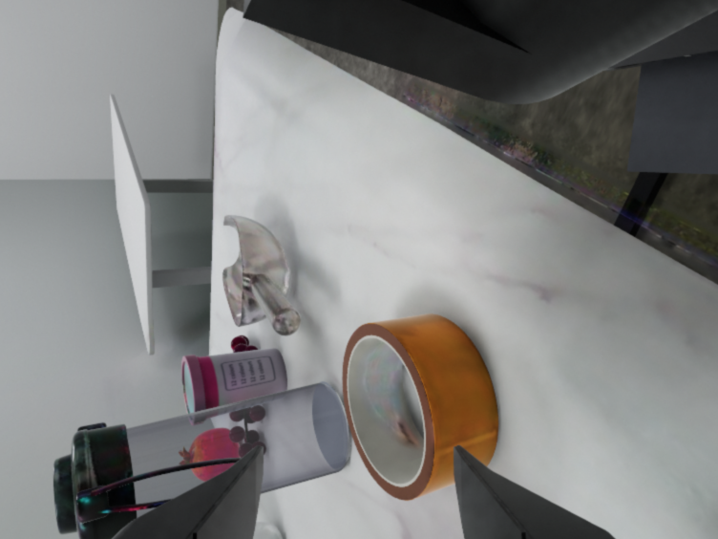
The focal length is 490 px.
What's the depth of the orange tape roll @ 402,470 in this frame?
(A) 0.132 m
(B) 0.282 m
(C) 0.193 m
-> (B)
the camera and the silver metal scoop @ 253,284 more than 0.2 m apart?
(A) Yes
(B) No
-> (A)
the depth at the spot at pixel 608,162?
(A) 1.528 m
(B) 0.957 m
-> (B)
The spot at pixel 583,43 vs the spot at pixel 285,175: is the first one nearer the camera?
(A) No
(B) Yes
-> (B)
